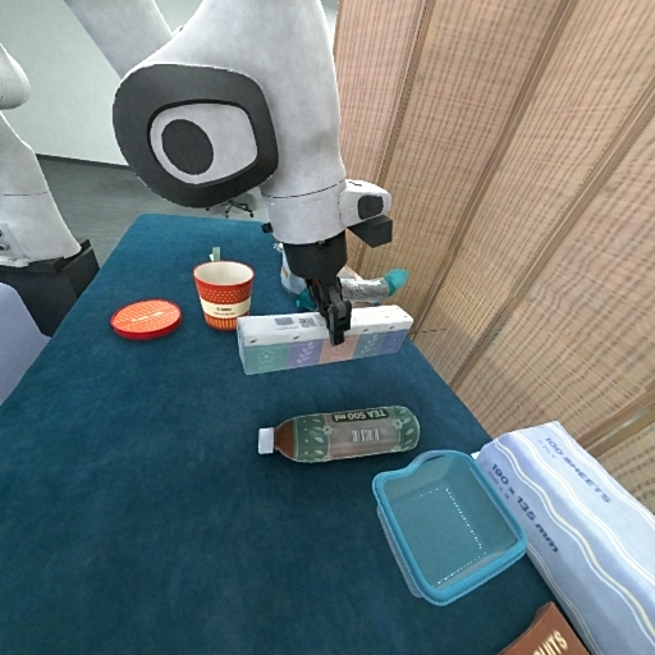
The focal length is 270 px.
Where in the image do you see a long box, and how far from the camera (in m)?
(268,344), 0.354 m

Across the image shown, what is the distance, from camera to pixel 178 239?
2.909 feet

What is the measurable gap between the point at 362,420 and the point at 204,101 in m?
0.366

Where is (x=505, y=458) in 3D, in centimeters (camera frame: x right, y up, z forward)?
(22.3, -16.4, 33.3)

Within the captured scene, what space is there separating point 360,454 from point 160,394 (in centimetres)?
31.5

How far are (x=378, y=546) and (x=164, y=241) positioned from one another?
0.964m

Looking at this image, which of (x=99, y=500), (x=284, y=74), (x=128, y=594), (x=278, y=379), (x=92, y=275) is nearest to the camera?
(x=284, y=74)

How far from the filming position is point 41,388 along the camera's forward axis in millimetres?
389

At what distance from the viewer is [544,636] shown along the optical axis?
247 mm

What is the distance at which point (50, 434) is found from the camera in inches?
13.44

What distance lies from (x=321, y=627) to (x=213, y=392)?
1.022ft

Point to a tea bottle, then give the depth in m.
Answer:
(372,430), 0.366 m

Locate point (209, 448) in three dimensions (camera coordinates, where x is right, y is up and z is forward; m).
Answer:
(-0.160, -0.163, 0.361)

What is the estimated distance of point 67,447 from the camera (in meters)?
0.333

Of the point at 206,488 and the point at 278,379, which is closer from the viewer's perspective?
the point at 206,488

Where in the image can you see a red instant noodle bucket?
[228,288]

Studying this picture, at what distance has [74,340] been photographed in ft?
1.542

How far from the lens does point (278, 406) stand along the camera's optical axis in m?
0.433

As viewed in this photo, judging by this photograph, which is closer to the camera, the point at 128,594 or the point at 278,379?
the point at 128,594

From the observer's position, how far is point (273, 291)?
0.723 m
